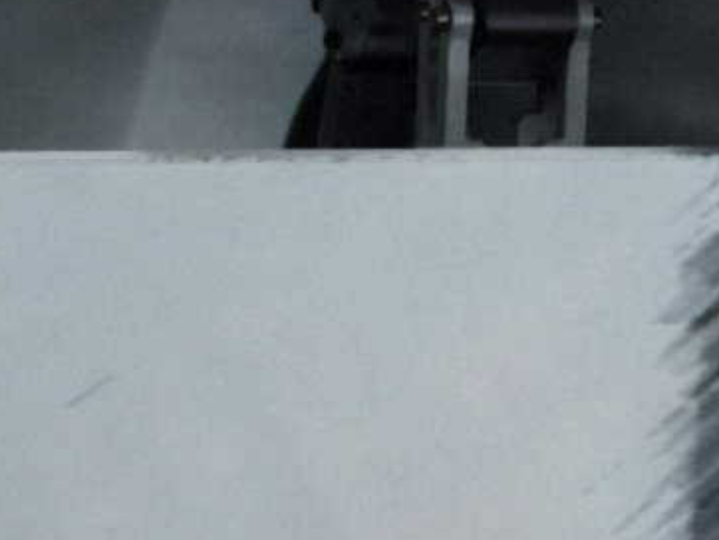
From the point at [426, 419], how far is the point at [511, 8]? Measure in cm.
~10.2 centimeters

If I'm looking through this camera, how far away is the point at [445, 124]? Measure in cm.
Around 116.8 centimeters.

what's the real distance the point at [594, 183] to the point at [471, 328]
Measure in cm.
Straight line: 5.4 centimeters.

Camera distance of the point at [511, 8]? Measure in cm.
It's 116.4 centimeters away.

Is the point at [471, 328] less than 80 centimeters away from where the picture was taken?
no

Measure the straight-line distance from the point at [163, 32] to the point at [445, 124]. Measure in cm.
Looks like 23.1 centimeters.

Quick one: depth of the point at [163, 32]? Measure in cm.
It's 138.3 centimeters away.

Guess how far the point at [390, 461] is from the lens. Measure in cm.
It's about 114.8 centimeters away.

